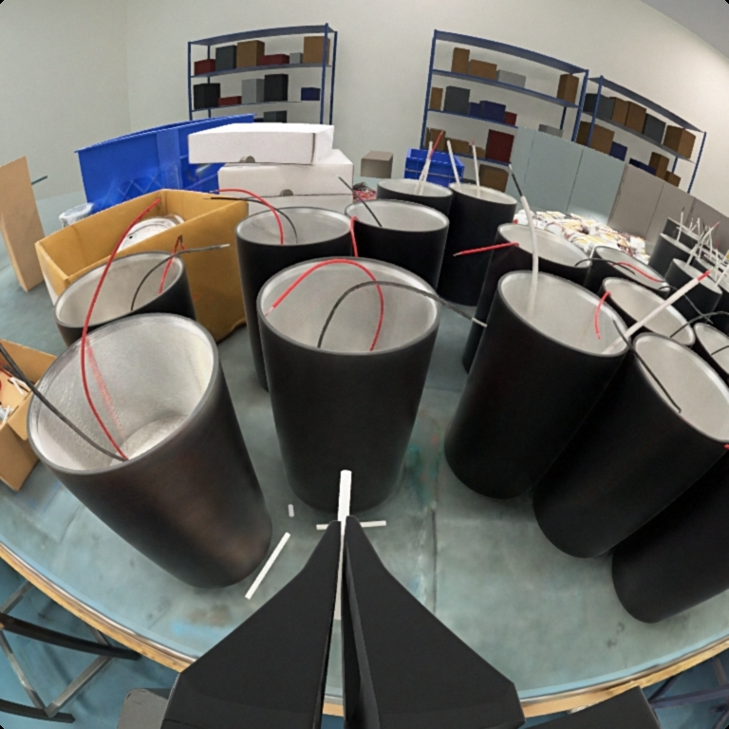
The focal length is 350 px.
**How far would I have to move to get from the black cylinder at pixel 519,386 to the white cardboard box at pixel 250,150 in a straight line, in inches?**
19 in

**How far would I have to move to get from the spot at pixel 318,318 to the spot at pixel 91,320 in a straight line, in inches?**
7 in

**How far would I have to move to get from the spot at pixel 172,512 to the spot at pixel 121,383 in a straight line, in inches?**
4 in

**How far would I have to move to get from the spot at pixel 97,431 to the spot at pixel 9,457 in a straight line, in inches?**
7 in

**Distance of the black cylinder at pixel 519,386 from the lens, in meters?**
0.19 m

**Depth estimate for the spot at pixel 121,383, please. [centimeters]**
17 cm

